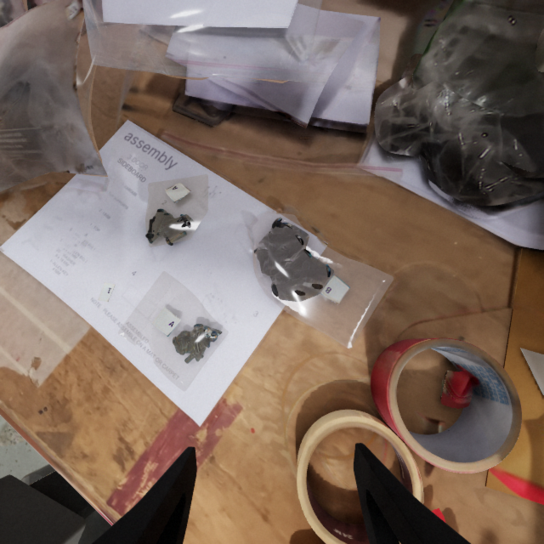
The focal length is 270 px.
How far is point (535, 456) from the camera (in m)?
0.22
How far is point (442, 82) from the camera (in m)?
0.26
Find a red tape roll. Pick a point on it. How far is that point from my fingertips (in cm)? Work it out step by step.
Where the fingertips would meet: pixel (274, 456), depth: about 11.4 cm
Red tape roll: pixel (482, 389), depth: about 21.4 cm
Ahead = object depth - fingertip depth = 21.4 - 11.4 = 10.0 cm
Right of the fingertips: about 16.6 cm
Down from the fingertips: about 1.5 cm
Distance = sqrt(ahead^2 + right^2 + down^2) = sqrt(10.0^2 + 16.6^2 + 1.5^2) = 19.4 cm
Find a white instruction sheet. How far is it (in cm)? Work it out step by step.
Location: (99, 250)
Edges: (101, 334), (234, 185)
Size in pixels = sqrt((234 - 101)^2 + (334 - 185)^2) = 200 px
Real size: about 21.3 cm
Distance from the camera = focal length * real size / size in pixels = 270 * 21.3 / 200 = 28.8 cm
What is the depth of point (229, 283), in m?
0.28
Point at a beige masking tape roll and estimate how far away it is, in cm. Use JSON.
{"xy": [337, 533], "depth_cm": 20.6}
